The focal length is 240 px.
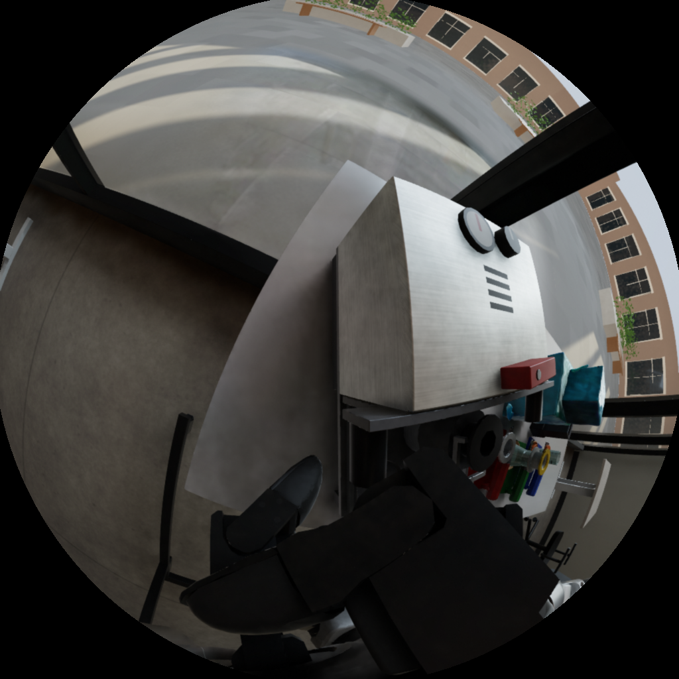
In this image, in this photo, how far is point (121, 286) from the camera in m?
0.698

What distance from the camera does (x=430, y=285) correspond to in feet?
0.346

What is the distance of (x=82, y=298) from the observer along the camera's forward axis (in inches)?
24.05

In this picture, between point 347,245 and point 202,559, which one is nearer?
point 347,245

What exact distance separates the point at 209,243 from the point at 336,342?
0.746m

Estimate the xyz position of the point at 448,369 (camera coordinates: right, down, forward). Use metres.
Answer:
(0.051, 0.014, 0.103)

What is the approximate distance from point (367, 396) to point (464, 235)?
11.3 cm

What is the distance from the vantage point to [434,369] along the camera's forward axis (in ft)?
0.330

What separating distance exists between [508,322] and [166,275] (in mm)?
1080

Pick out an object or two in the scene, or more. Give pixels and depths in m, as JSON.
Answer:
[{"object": "silver metal box", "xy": [424, 259], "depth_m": 0.107}]

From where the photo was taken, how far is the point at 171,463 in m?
0.598

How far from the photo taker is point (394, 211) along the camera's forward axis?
109 mm

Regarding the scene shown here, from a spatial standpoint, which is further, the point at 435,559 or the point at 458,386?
the point at 458,386

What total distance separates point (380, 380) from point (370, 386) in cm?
1.1

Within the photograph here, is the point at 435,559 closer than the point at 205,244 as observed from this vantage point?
Yes

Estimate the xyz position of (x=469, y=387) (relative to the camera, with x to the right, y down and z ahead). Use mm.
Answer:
(66, 24, 107)

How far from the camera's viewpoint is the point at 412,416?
95 millimetres

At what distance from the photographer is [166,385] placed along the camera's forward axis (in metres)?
0.740
